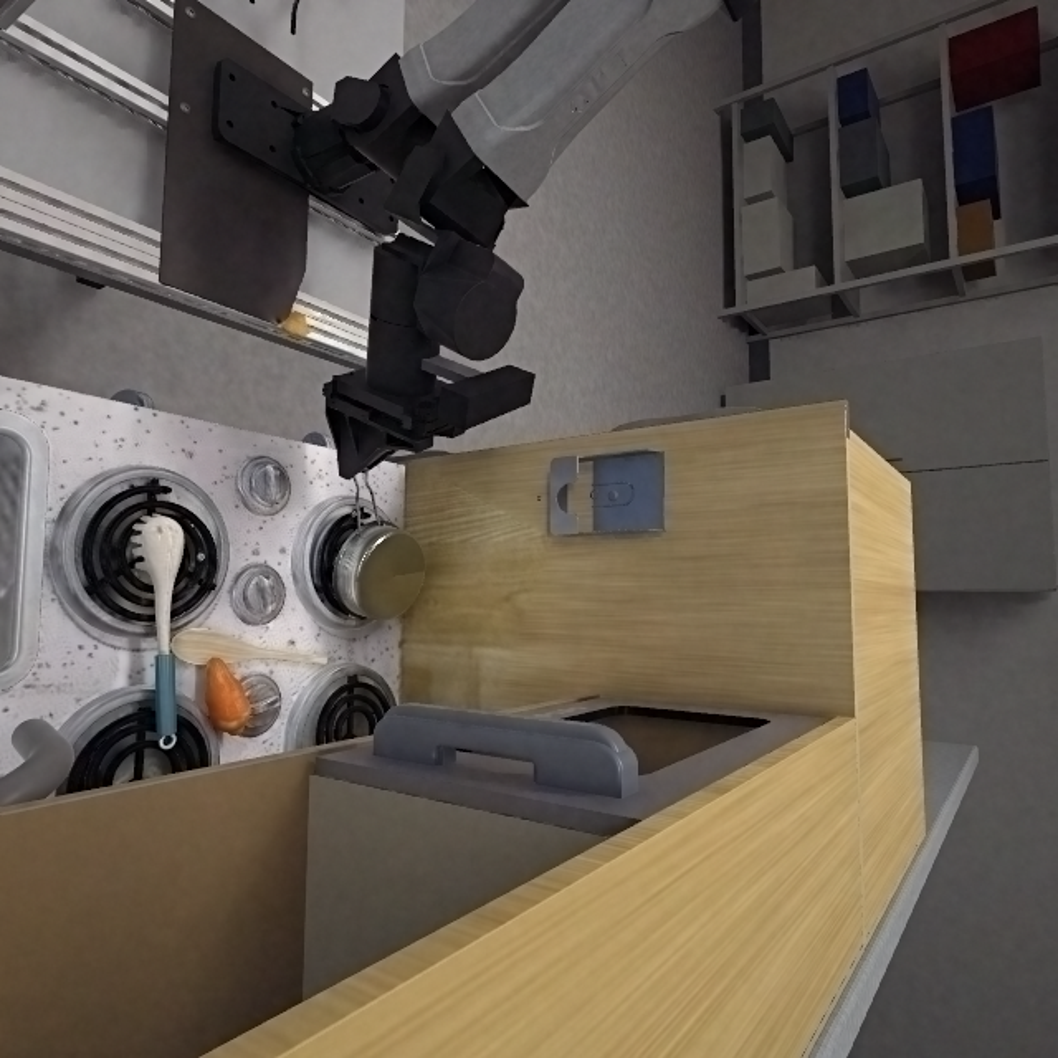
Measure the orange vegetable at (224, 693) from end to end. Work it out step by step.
True span: about 6.5 cm
Opposite edges: (215, 657), (236, 735)
Apparent span = sqrt((236 - 215)^2 + (735 - 657)^2) = 81 px
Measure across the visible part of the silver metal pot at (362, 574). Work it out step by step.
True span: about 8.1 cm
Opposite edges: (345, 539), (424, 557)
Apparent span = sqrt((424 - 345)^2 + (557 - 539)^2) = 81 px
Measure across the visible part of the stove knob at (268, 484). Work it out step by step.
True span: about 3.5 cm
Opposite edges: (268, 464), (268, 505)
Apparent span = 505 - 464 = 41 px
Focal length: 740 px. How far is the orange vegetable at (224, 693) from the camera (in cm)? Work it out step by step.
Depth = focal length * true span / apparent span = 740 * 6.5 / 81 = 59.4 cm
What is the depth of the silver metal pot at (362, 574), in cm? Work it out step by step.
Depth = focal length * true span / apparent span = 740 * 8.1 / 81 = 74.0 cm
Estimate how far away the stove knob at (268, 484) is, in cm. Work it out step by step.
Depth = focal length * true span / apparent span = 740 * 3.5 / 41 = 63.2 cm
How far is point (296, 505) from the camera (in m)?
0.69
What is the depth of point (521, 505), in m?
0.72
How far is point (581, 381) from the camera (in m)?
2.34
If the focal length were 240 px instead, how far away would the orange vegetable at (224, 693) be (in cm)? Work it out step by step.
Depth = focal length * true span / apparent span = 240 * 6.5 / 81 = 19.3 cm
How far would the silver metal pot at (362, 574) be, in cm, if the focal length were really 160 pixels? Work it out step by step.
Depth = focal length * true span / apparent span = 160 * 8.1 / 81 = 16.0 cm
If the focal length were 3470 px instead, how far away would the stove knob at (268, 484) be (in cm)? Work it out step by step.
Depth = focal length * true span / apparent span = 3470 * 3.5 / 41 = 296.2 cm
